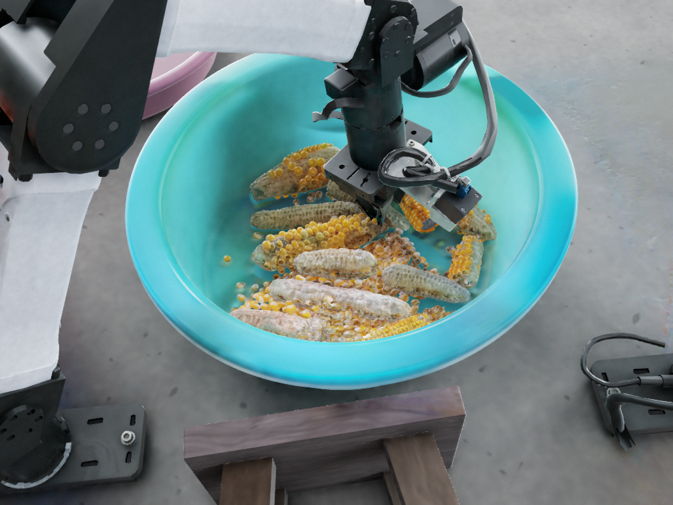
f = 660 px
Operator: Determine the distance from the big patchy corn cob at (290, 178) to the wooden stool at (425, 422). (Unit: centimetres)
Robot: ~36.0 cm.
Operator: Say the depth of the surface at (461, 39). (Unit: centimetres)
Robot: ~60.0 cm.
Operator: At what distance from the camera does the surface at (401, 216) appear, in centimetres?
Robot: ~74.2 cm.
Operator: Say the depth of the big patchy corn cob at (290, 178). (Unit: centimetres)
Robot: ~76.2 cm.
